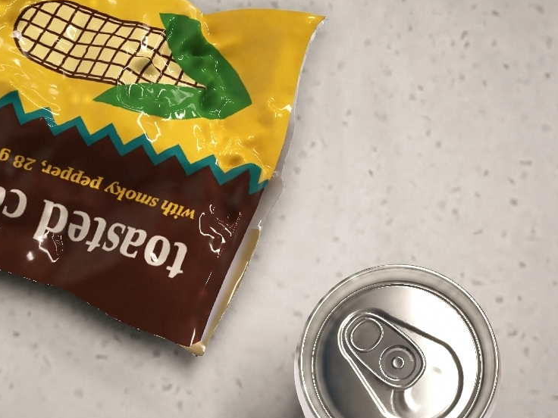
The photo places pixel (x=75, y=383) at a depth of 52.5 centimeters.
Comparing how far pixel (x=343, y=341) and pixel (x=258, y=237) are from the camera, the farther is pixel (x=258, y=237).
The actual distance between pixel (x=343, y=341) and pixel (x=93, y=138) is close to 13.7 centimeters.
Pixel (x=543, y=385) has a depth from the camera of 51.6 centimeters.
The range from the camera to pixel (x=93, y=138) is 51.4 centimeters.
The camera's distance to pixel (x=139, y=13) comes out to 53.7 centimeters.
In the real scene, pixel (x=75, y=383) and pixel (x=503, y=129) are separated by 17.2 centimeters, point to point.
In this image, the depth of pixel (x=503, y=129) is roughly 53.9 centimeters.
